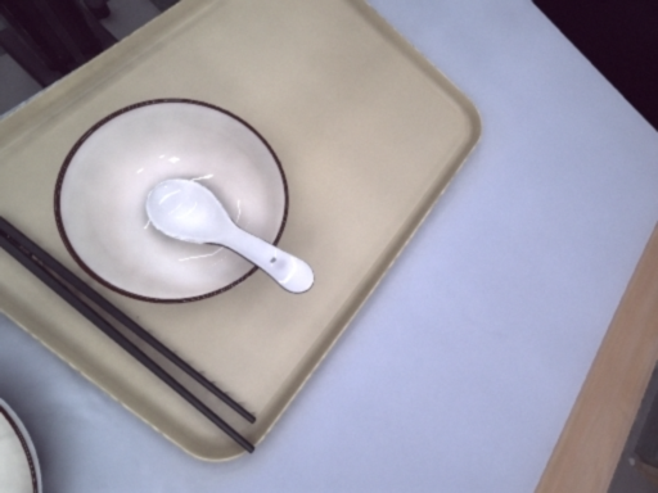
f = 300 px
1. Compute the depth of the black chopstick at (x=217, y=392) in camera coordinates. [mm] Answer in a sentence.
From the viewpoint of this photo, the black chopstick at (x=217, y=392) is 204 millimetres away.
2. Compute the depth of the spot at (x=122, y=286) in camera coordinates. [mm] Answer in a sentence.
From the viewpoint of this photo, the spot at (x=122, y=286) is 153 millimetres away.
3. Compute the depth of the white ceramic spoon at (x=197, y=220) in camera coordinates. [mm] Answer in a sentence.
From the viewpoint of this photo, the white ceramic spoon at (x=197, y=220) is 206 millimetres away.
4. Compute the depth of the spot at (x=217, y=369) in camera coordinates. [mm] Answer in a sentence.
From the viewpoint of this photo, the spot at (x=217, y=369) is 211 millimetres away.
5. Compute the depth of the spot at (x=125, y=134) in camera coordinates. [mm] Answer in a sentence.
From the viewpoint of this photo, the spot at (x=125, y=134) is 175 millimetres away.
6. Compute the depth of the spot at (x=280, y=424) in camera coordinates. [mm] Answer in a sentence.
From the viewpoint of this photo, the spot at (x=280, y=424) is 216 millimetres away.
7. Please compare the spot at (x=515, y=159) and the spot at (x=75, y=158) and say which is nearer to the camera. Answer in a sentence.
Of the two, the spot at (x=515, y=159) and the spot at (x=75, y=158), the one nearest the camera is the spot at (x=75, y=158).
